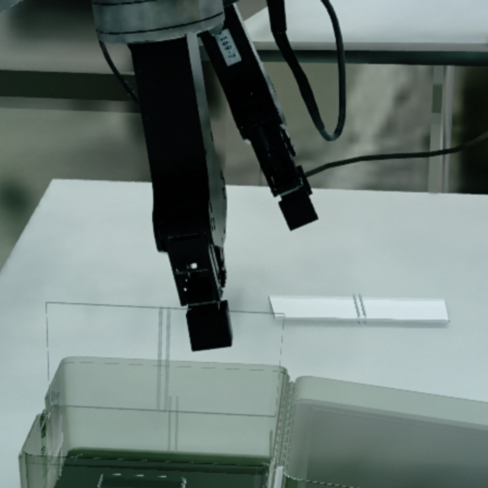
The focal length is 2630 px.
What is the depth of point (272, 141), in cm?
150.0
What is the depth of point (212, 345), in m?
1.177
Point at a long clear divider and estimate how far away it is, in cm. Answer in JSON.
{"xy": [439, 310], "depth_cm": 157.3}
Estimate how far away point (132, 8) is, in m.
1.122
